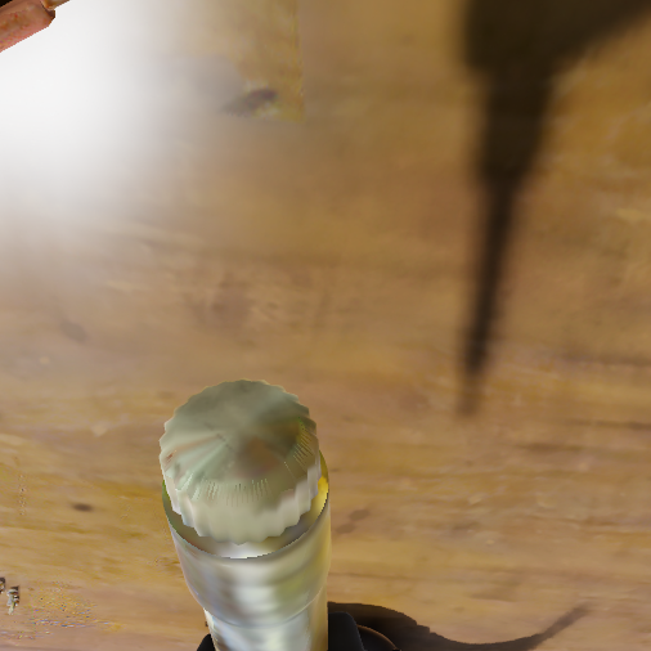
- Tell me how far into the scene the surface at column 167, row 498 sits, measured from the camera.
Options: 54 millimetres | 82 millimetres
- 82 millimetres
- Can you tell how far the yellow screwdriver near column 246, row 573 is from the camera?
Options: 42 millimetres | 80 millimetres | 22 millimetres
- 80 millimetres
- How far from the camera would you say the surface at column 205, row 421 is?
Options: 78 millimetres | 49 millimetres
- 78 millimetres
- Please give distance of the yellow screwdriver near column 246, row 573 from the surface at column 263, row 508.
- 8 millimetres
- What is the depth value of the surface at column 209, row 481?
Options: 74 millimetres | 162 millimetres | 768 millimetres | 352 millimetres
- 74 millimetres
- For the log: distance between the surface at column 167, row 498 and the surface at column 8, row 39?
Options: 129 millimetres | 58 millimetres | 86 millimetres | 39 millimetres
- 86 millimetres
